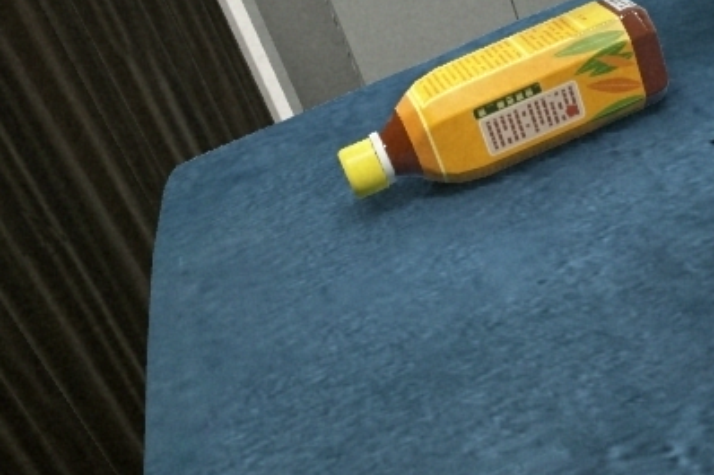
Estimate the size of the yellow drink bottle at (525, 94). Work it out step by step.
True span: about 18.2 cm
Opposite edges: (378, 158), (658, 37)
Span in pixels = sqrt((658 - 378)^2 + (158 - 37)^2) = 305 px
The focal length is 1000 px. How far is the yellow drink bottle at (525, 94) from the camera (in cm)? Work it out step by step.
Depth = focal length * true span / span in pixels = 1000 * 18.2 / 305 = 59.7 cm
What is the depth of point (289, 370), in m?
0.51
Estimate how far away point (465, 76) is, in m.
0.59
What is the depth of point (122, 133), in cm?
96.8
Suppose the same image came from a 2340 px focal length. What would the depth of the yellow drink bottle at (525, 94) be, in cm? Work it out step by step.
Depth = focal length * true span / span in pixels = 2340 * 18.2 / 305 = 139.6 cm
